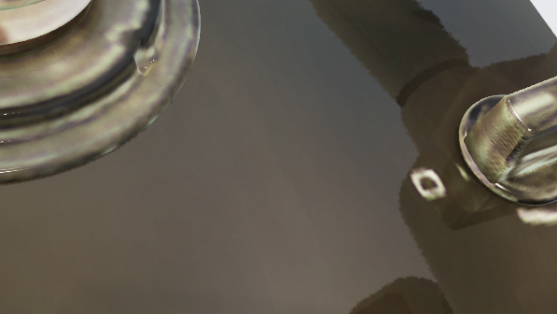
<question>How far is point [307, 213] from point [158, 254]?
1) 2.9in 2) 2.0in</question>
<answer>2)</answer>
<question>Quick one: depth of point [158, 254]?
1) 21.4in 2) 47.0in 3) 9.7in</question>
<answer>3)</answer>
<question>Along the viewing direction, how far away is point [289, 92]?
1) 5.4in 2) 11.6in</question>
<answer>2)</answer>
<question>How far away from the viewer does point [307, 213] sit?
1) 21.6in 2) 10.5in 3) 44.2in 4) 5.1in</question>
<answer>2)</answer>
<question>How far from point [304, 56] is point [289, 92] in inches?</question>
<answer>0.7in.</answer>
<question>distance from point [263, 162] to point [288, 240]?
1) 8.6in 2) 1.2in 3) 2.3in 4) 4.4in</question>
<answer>2)</answer>
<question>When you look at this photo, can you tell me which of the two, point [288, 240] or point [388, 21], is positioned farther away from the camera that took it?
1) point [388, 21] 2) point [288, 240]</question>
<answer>1)</answer>
